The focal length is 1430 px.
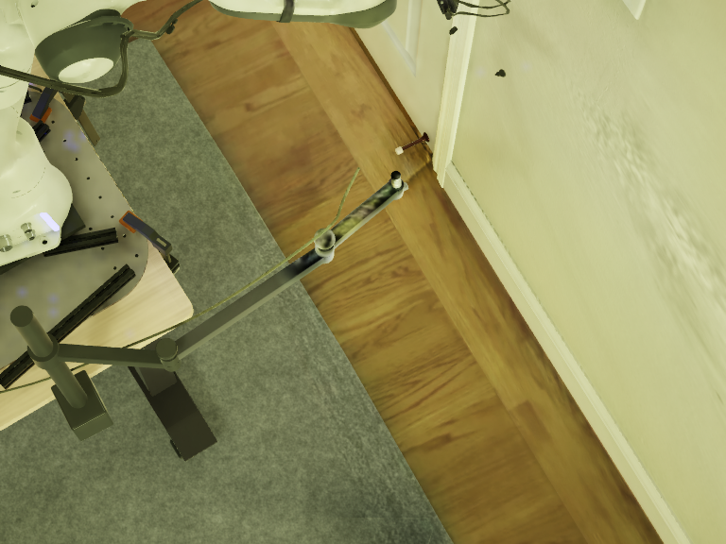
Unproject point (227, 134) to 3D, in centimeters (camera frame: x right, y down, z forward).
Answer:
(-30.9, -31.3, 326.4)

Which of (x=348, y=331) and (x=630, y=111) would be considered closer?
(x=630, y=111)

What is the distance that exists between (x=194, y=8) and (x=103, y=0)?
172.4 centimetres

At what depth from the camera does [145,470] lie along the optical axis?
299.4 cm

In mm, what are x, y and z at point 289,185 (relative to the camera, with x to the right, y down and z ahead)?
(-165, -194, 3223)

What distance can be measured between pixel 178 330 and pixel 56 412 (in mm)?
310

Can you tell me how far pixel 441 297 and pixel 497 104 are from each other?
62.4 cm

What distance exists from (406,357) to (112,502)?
690mm

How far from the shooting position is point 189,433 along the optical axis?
2.922 metres

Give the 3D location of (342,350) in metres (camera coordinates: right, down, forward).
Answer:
(-0.044, 0.170, 3.089)

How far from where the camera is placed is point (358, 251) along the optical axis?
317.2cm

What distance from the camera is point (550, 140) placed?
2.473m

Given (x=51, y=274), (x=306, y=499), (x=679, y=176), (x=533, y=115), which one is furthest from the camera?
(x=306, y=499)

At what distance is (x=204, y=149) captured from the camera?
3.244m

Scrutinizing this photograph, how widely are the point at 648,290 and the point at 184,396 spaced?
1027 mm

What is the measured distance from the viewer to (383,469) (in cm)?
300.2

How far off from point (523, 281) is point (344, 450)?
0.517 meters

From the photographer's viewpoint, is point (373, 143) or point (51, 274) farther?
point (373, 143)

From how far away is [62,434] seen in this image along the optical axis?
301.8 cm

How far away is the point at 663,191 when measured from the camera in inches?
84.16

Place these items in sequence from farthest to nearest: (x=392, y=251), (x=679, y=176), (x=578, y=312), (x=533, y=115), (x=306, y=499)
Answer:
(x=392, y=251), (x=306, y=499), (x=578, y=312), (x=533, y=115), (x=679, y=176)

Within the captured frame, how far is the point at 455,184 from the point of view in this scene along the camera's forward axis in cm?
312.0

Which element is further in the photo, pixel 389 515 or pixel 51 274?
pixel 389 515
